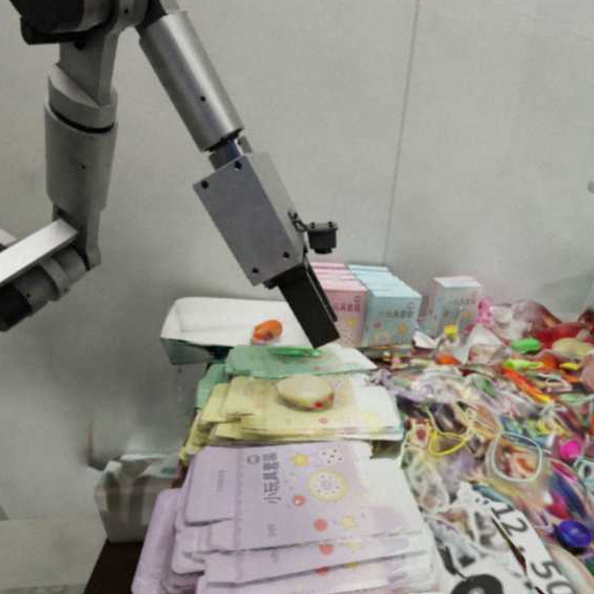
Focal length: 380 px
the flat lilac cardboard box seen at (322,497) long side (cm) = 14.8
